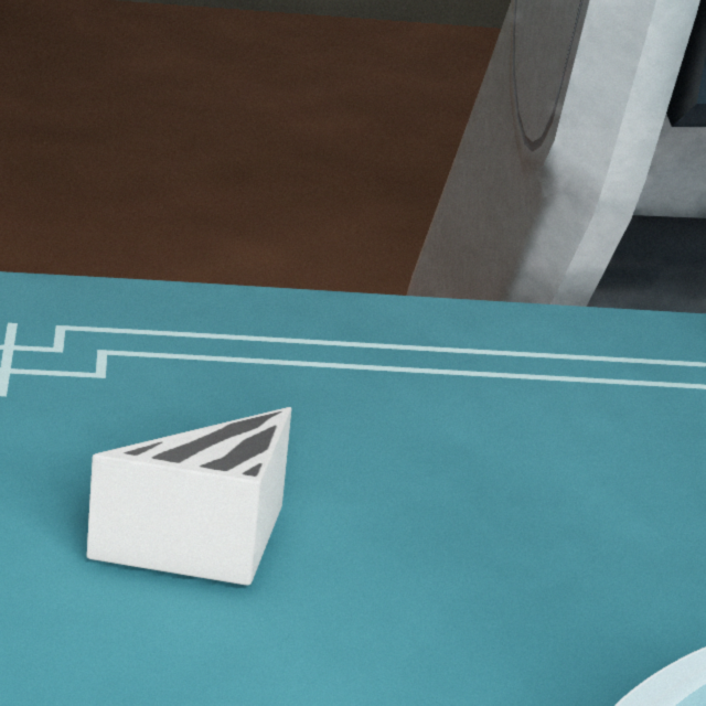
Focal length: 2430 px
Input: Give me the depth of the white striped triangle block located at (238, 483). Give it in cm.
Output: Estimated at 59.4cm.
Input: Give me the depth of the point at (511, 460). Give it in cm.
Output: Estimated at 68.5cm.
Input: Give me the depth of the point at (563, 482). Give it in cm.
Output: Estimated at 67.6cm.
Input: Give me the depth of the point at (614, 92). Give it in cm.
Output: Estimated at 80.1cm.
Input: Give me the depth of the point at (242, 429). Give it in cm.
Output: Estimated at 61.7cm.
